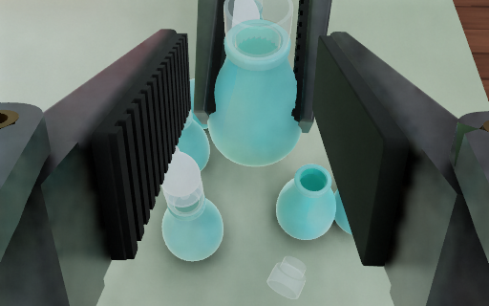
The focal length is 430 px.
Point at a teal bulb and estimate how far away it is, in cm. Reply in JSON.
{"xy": [265, 121], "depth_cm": 14.1}
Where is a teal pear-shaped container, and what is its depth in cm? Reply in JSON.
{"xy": [309, 212], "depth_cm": 24.2}
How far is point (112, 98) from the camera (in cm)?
6.2
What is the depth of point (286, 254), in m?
0.27
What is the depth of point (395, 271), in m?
0.06
